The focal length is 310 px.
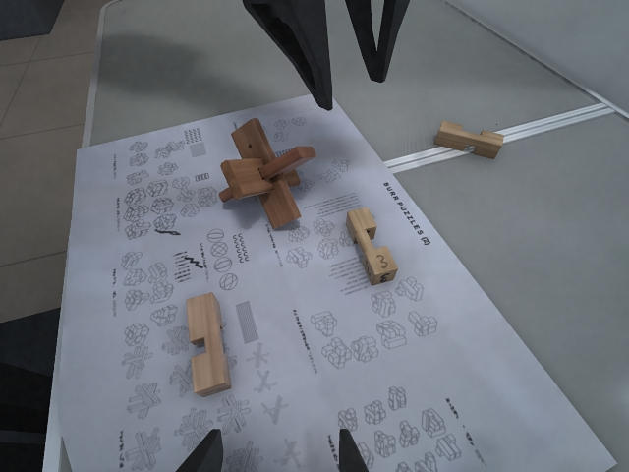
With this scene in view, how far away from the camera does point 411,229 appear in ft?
0.887

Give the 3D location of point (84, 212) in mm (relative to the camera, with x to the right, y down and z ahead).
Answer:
(-212, -21, 288)

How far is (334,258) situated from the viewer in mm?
255

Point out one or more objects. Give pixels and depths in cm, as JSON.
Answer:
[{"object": "light wooden burr stick", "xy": [207, 324], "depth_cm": 20.6}, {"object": "brown wooden cross burr puzzle", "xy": [275, 165], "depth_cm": 24.1}]

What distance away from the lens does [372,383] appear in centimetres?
20.0

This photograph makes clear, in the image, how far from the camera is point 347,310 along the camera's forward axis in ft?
0.752

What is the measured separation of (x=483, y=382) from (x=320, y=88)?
21.4 centimetres

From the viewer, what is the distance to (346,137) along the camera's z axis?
344mm

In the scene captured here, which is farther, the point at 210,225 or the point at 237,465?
the point at 210,225

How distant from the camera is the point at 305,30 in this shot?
0.526 feet

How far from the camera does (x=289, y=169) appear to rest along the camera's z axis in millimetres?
256

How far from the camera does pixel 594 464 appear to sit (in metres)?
0.175

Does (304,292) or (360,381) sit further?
(304,292)

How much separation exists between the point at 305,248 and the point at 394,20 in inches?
6.58

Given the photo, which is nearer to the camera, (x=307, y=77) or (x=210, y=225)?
(x=307, y=77)

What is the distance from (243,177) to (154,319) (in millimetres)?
121

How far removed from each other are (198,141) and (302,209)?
154 mm

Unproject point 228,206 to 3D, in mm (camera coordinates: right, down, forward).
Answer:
(-79, -27, 289)
